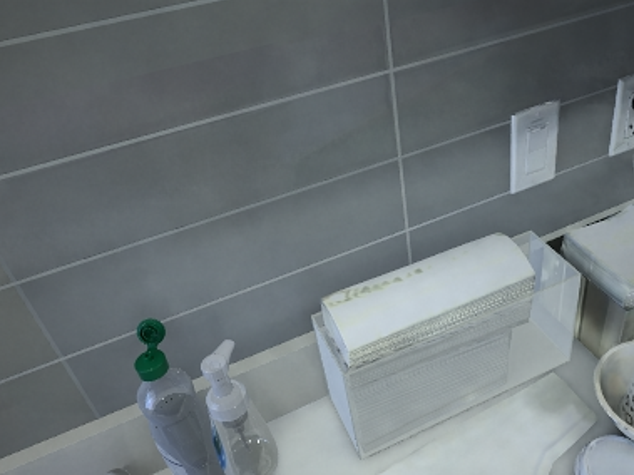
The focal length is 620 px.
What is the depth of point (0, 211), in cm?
52.9
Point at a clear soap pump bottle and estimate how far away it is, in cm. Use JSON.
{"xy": [233, 418], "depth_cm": 66.2}
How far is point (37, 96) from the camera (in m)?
0.50
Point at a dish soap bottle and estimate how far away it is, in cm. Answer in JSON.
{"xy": [176, 427], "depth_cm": 61.9}
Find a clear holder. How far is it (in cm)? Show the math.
Position in the image: (472, 355)
Edge pixels: (328, 390), (578, 293)
Size in pixels = sqrt((578 - 328)**2 + (390 - 293)**2) = 268 px
Actual size ~ 32.5 cm
Distance = focal length * actual size / size in pixels = 620 * 32.5 / 268 = 75.2 cm
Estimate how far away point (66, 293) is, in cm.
59.5
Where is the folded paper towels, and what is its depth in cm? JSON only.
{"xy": [482, 265], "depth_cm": 70.9}
